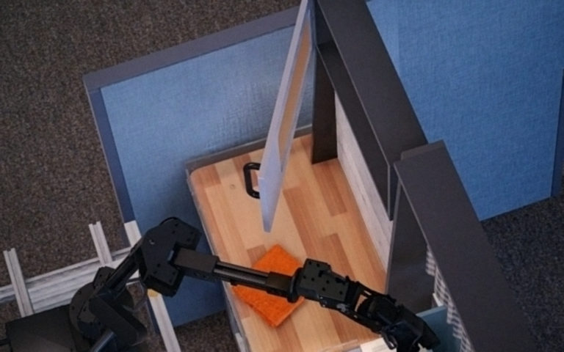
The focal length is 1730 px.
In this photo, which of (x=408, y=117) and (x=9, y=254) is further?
(x=9, y=254)

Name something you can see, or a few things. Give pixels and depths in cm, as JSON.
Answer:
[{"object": "microwave door", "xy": [280, 153], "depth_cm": 242.9}]

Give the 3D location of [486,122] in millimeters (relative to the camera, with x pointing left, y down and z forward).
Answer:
(-371, -98, 3133)

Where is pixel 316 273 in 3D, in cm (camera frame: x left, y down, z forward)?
(-4.6, 13.1, 232.5)

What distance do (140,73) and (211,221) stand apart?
29.4 centimetres

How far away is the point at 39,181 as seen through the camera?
3509mm

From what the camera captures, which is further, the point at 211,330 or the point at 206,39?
the point at 211,330

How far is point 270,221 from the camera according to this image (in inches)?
94.80

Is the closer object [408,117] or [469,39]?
[408,117]

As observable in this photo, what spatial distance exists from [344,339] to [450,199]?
21.58 inches

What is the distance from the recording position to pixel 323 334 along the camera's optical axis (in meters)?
2.717

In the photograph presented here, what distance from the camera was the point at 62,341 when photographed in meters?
2.641

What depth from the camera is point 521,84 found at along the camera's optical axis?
121.06 inches

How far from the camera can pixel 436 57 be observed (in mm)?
2921

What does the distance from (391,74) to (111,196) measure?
123.3 cm

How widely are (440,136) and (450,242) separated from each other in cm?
94.0

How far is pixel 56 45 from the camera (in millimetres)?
3678

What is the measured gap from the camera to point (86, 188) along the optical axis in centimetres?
349.5
